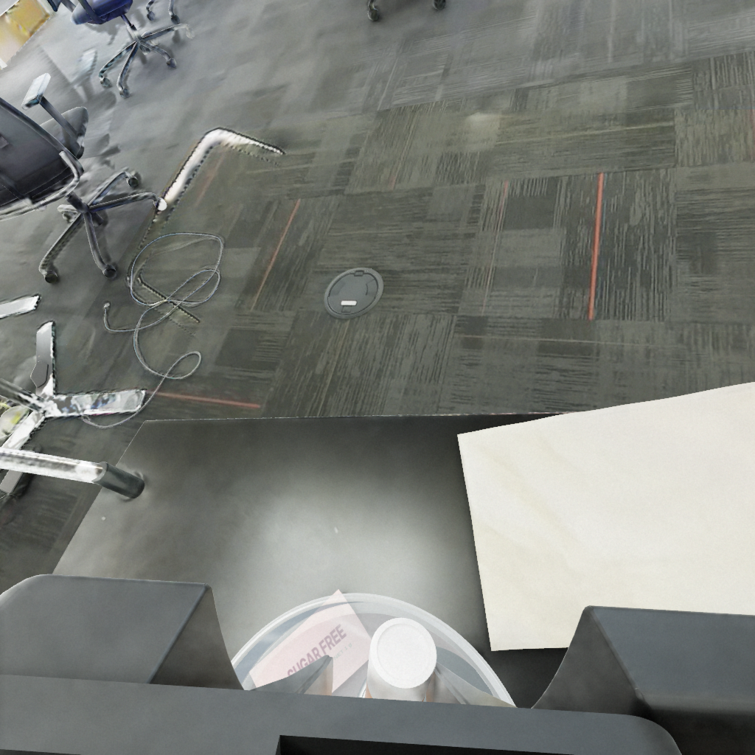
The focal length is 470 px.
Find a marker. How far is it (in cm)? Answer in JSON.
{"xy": [402, 669], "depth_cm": 12.2}
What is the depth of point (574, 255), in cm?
149.9
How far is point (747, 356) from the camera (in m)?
1.19
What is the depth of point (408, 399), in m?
1.43
